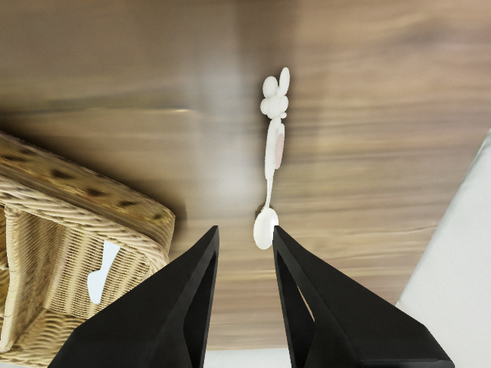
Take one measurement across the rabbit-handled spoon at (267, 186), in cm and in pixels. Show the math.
Real span ~ 17.9 cm
Endpoints: (262, 249), (276, 79)
Span in pixels = sqrt((276 - 262)**2 + (249 - 79)**2) = 171 px
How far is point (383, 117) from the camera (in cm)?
17.1
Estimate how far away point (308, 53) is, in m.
0.148
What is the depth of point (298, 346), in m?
0.077
